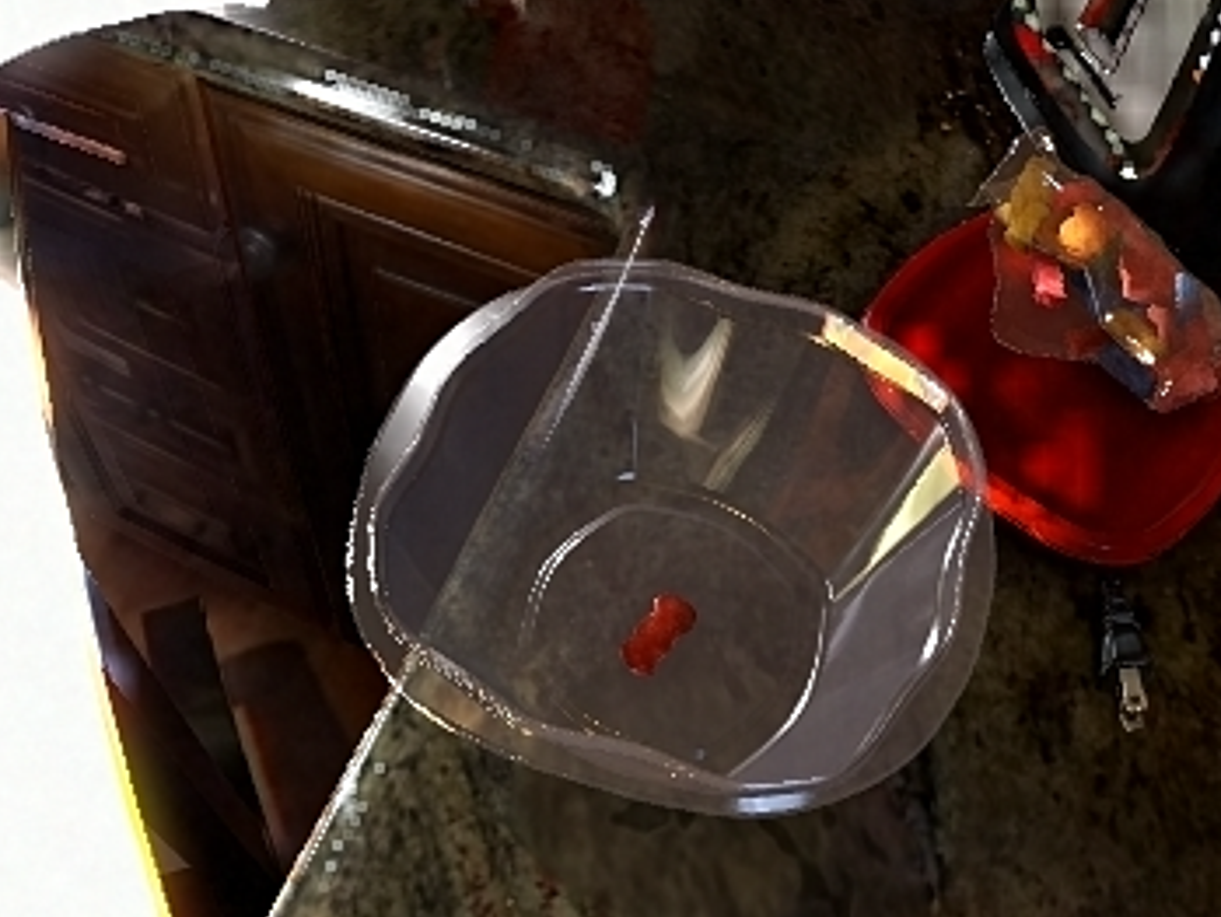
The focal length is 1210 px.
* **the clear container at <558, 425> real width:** 178 mm.
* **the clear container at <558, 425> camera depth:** 394 mm.
